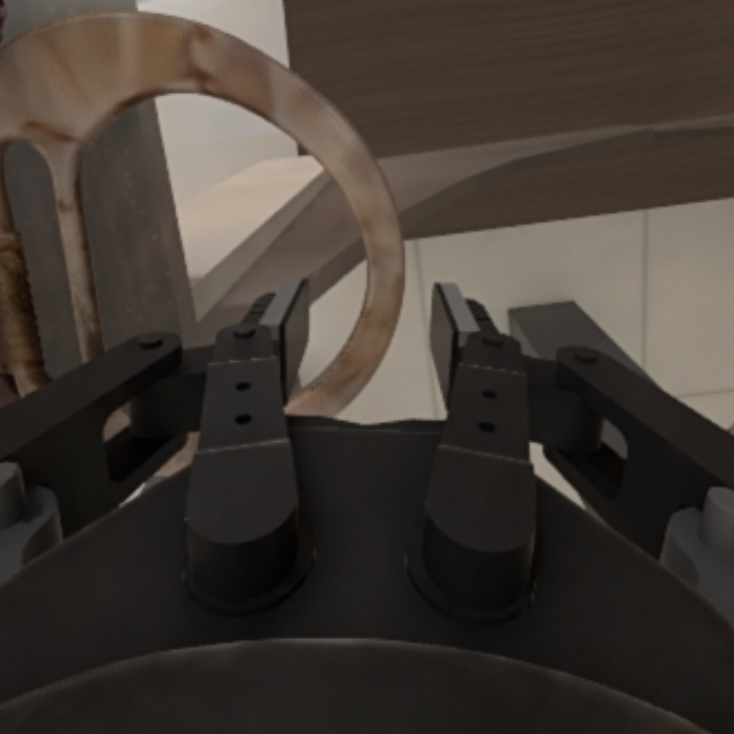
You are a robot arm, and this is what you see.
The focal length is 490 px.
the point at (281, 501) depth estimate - 2.4 in
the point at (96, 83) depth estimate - 5.1 in
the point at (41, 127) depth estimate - 5.3 in
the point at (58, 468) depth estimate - 3.4 in
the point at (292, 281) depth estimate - 5.7 in
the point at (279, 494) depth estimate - 2.4 in
